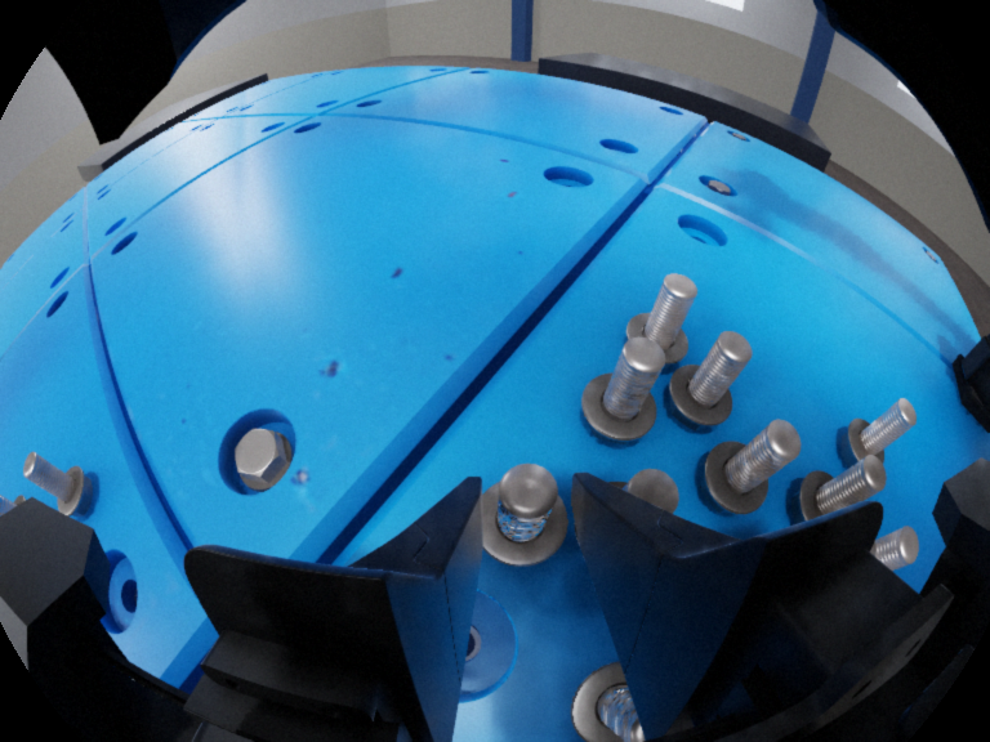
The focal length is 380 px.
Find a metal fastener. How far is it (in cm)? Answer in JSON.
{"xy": [716, 469], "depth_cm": 13.3}
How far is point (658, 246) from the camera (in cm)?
24.4
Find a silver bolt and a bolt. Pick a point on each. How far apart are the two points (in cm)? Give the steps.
Silver bolt: at (536, 501), depth ≈ 9.5 cm
Bolt: at (254, 459), depth ≈ 15.1 cm
Gap in the image plane ≈ 12.3 cm
Depth gap = 15.1 - 9.5 = 5.6 cm
Total distance = √(gap in the image plane² + depth gap²) = √(12.3² + 5.6²) = 13.5 cm
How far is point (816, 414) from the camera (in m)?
0.16
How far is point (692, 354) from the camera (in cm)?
18.6
